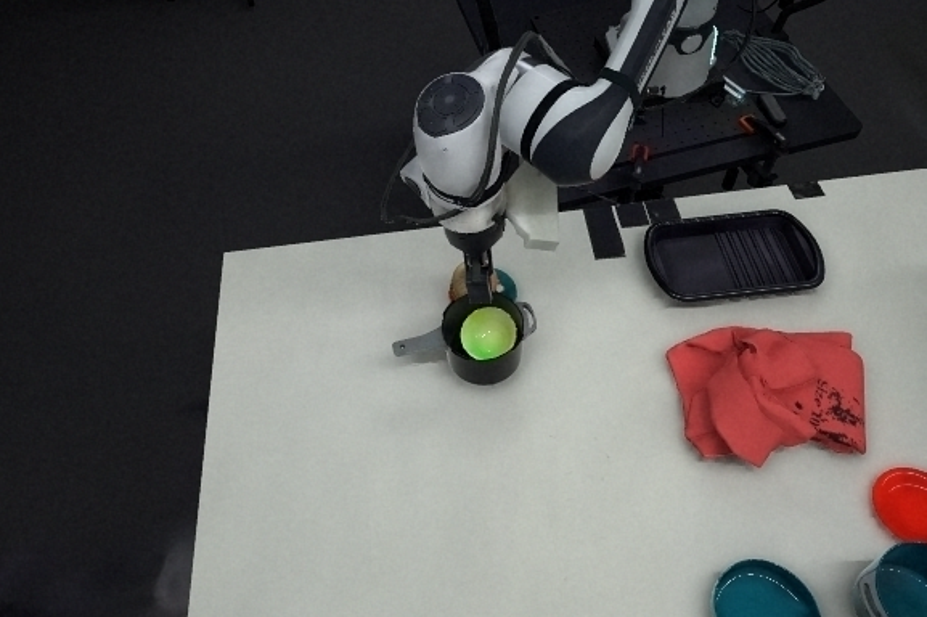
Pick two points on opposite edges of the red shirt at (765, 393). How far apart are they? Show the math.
Real size ≈ 18.0 cm
Edge pixels: (763, 327), (767, 457)
Size in the image = sqrt((767 - 763)^2 + (457 - 327)^2) = 130 px
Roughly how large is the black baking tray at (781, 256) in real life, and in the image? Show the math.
Real size ≈ 25.9 cm
Edge pixels: (647, 264), (819, 246)
Size in the image = sqrt((819 - 647)^2 + (264 - 246)^2) = 173 px
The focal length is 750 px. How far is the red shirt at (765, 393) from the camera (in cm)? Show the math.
Depth = focal length * real size / size in the image = 750 * 18.0 / 130 = 103.8 cm
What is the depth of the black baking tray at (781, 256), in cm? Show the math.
Depth = focal length * real size / size in the image = 750 * 25.9 / 173 = 112.3 cm
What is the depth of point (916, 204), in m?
1.20
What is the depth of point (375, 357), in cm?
112.6
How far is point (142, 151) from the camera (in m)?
2.62
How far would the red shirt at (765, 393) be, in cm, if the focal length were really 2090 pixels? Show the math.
Depth = focal length * real size / size in the image = 2090 * 18.0 / 130 = 289.4 cm
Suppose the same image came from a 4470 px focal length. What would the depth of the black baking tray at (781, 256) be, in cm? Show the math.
Depth = focal length * real size / size in the image = 4470 * 25.9 / 173 = 669.2 cm
